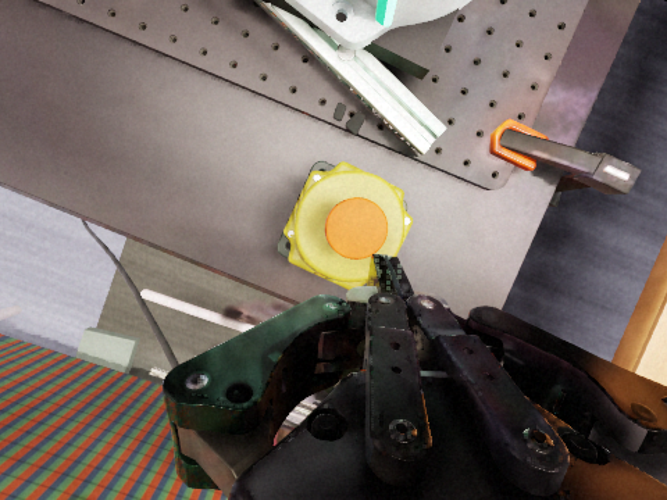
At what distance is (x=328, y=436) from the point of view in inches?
3.23

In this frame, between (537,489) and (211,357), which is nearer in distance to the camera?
(537,489)

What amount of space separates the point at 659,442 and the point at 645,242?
1.451m

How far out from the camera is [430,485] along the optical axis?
7.2 cm

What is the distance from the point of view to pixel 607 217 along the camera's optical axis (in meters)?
1.227

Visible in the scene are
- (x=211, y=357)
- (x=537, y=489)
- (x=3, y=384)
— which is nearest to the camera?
(x=537, y=489)

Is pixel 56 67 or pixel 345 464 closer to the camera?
pixel 345 464

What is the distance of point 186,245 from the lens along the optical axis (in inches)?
12.96

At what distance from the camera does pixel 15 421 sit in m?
0.735

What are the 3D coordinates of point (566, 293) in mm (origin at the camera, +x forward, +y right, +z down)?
(1239, 711, 134)

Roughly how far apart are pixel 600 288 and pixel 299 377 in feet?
4.617

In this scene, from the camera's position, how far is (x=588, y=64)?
0.337 metres

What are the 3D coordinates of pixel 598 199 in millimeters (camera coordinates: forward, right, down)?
(1220, 794, -153)

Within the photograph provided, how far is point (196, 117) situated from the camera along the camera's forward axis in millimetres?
321

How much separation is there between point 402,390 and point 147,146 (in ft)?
1.030

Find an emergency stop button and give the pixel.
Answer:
(348, 227)

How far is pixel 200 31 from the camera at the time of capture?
305mm

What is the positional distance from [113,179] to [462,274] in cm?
30.7
